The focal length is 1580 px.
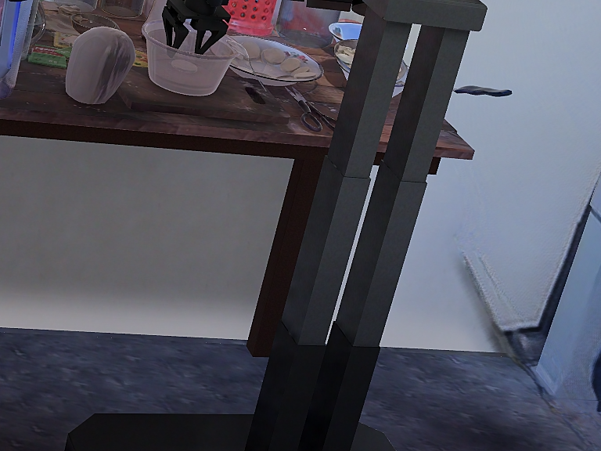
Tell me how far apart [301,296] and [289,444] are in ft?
0.83

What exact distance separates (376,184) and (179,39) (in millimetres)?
552

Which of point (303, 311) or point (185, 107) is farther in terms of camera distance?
point (185, 107)

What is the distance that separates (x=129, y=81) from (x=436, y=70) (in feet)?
2.31

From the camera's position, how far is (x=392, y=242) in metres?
2.39

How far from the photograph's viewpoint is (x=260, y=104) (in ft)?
9.27

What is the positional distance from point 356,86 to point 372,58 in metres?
0.06

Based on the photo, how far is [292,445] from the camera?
2499mm

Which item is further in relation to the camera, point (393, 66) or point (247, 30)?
point (247, 30)

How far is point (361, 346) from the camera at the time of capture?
2.46 meters

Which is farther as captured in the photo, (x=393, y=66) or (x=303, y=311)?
(x=303, y=311)

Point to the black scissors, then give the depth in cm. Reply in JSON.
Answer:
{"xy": [307, 109], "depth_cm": 287.1}

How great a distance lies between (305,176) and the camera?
135.23 inches

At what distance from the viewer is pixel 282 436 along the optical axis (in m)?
2.48

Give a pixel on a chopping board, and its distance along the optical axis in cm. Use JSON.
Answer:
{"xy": [231, 88], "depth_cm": 286.3}

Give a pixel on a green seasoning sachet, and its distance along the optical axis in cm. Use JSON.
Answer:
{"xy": [45, 54], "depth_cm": 281.7}

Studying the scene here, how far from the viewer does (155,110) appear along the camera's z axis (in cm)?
270.3

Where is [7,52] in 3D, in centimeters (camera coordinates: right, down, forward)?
(-46.2, -27.2, 249.2)

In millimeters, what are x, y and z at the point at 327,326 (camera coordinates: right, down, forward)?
(41, 154, 2417)

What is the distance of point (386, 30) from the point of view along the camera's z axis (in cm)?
221.3
